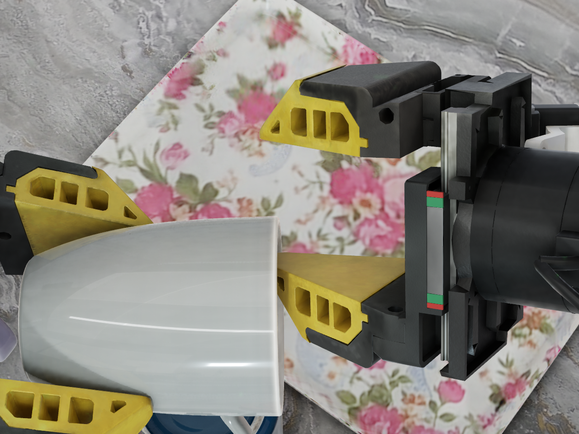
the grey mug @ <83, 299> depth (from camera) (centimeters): 50.5
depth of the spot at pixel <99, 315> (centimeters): 50.3
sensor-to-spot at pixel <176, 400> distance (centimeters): 51.3
